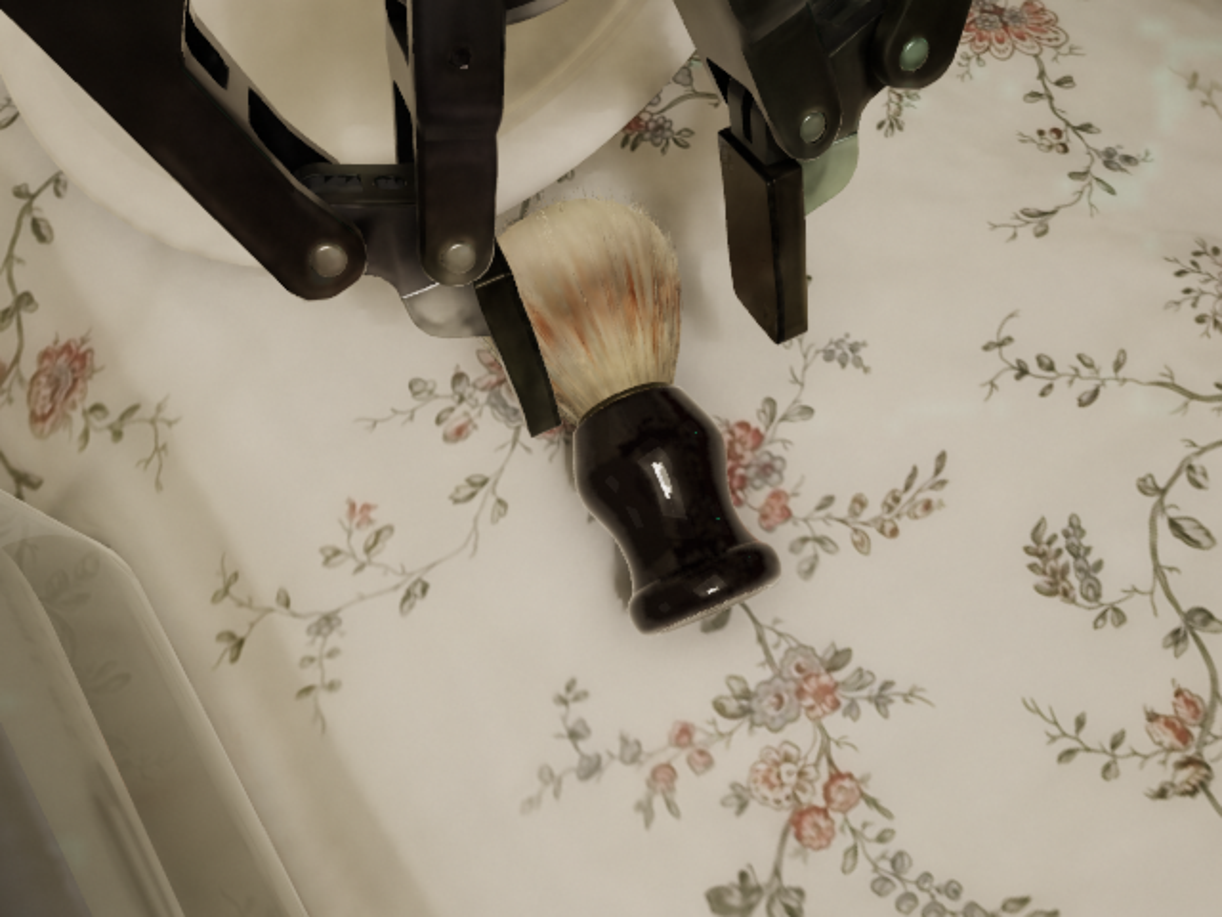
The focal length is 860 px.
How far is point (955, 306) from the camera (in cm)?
23.3
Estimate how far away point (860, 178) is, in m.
0.246
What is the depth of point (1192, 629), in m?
0.206
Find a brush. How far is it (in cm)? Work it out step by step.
Position in the image: (625, 287)
Opposite edges: (568, 200), (709, 616)
Size in the image = √((709 - 568)² + (616 - 200)²) = 439 px
Physical size ≈ 9.9 cm
Depth = focal length × physical size / size in the image = 860 × 9.9 / 439 = 19.4 cm
